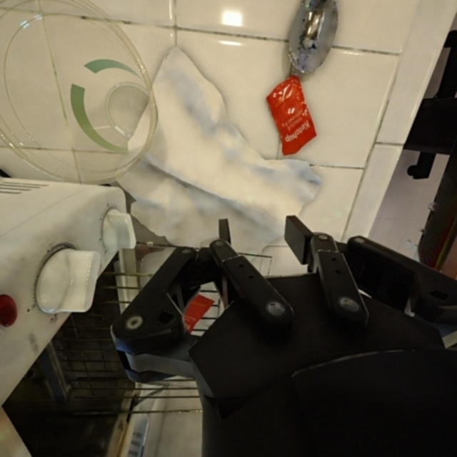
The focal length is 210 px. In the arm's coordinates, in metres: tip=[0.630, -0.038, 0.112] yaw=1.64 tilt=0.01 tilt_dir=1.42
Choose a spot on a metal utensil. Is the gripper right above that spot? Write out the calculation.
Metal utensil: at (309, 23)
Where the gripper would land: (243, 198)
Offset right in the image ≈ 0.065 m
Offset up in the image ≈ 0.156 m
Image right, in the arm's axes = (cos(yaw), sin(yaw)) = (cos(1.64), sin(1.64)) = (-0.069, 0.998)
Image up, in the arm's axes = (-sin(yaw), cos(yaw)) = (-0.998, -0.069)
Move = offset right × image right + offset up × image up = 0.065 × (-0.069, 0.998) + 0.156 × (-0.998, -0.069) = (-0.160, 0.054) m
Goal = tip + move = (0.630, -0.038) + (-0.160, 0.054) = (0.470, 0.016) m
Distance to move = √((-0.160)² + 0.054²) = 0.169 m
Lined up (within 0.02 m)? 0.169 ≥ 0.02, so no
